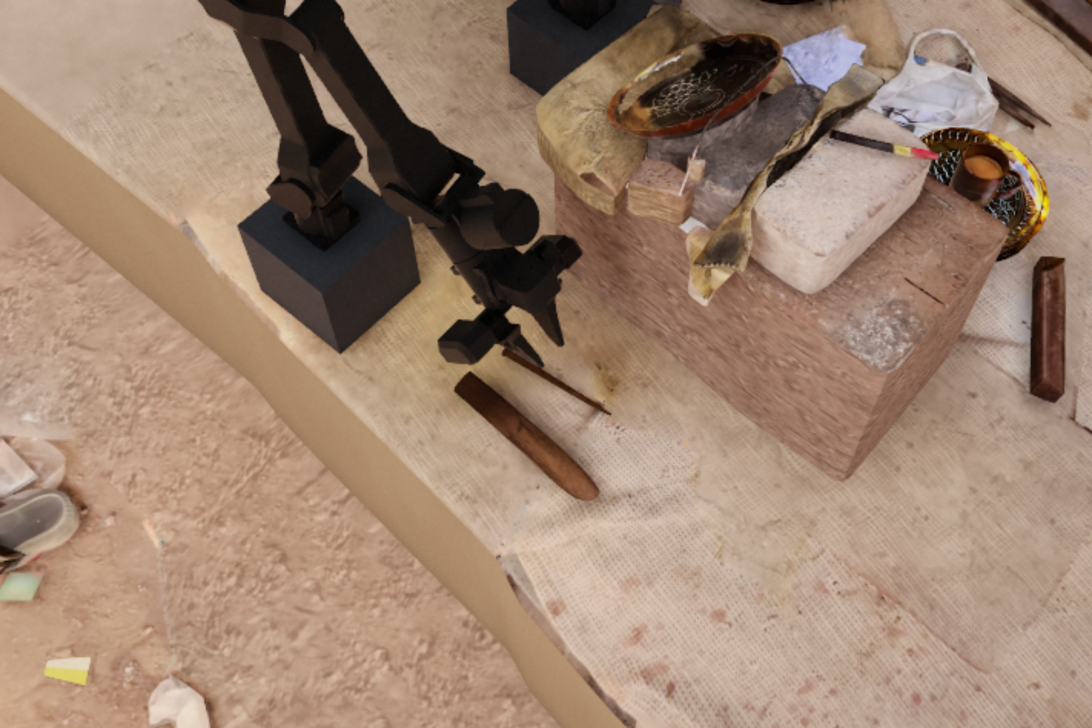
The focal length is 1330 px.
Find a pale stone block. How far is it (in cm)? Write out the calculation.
Pixel: (865, 200)
Opposite edges: (765, 267), (909, 130)
Span in the image = sqrt((909 - 765)^2 + (267 - 130)^2) = 199 px
True span: about 21.7 cm
Depth = focal length * true span / span in the image = 1330 * 21.7 / 199 = 145.0 cm
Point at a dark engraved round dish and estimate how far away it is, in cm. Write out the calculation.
Pixel: (713, 65)
Opposite edges: (614, 127), (780, 44)
Span in the image = sqrt((780 - 614)^2 + (127 - 44)^2) = 186 px
True span: about 19.9 cm
Depth = focal length * true span / span in the image = 1330 * 19.9 / 186 = 142.3 cm
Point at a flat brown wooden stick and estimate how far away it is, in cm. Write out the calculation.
Pixel: (556, 456)
Opposite edges: (462, 378), (594, 499)
Span in the image = sqrt((594 - 462)^2 + (499 - 378)^2) = 179 px
True span: about 21.6 cm
Depth = focal length * true span / span in the image = 1330 * 21.6 / 179 = 160.5 cm
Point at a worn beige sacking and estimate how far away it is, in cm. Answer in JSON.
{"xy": [570, 149], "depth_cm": 144.7}
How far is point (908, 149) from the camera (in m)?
1.392
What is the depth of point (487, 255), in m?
1.380
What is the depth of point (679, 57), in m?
1.513
